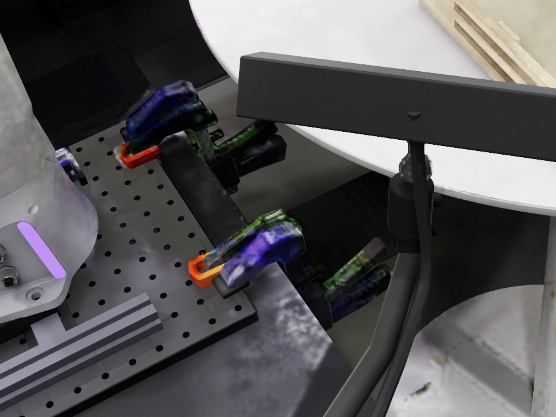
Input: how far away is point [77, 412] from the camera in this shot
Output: 85.2 cm
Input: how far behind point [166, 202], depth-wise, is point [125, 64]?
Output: 17.6 cm
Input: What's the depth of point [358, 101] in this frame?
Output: 47.8 cm
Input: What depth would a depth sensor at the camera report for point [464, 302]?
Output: 203.0 cm
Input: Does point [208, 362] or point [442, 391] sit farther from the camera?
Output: point [442, 391]
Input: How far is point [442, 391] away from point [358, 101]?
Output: 149.9 cm
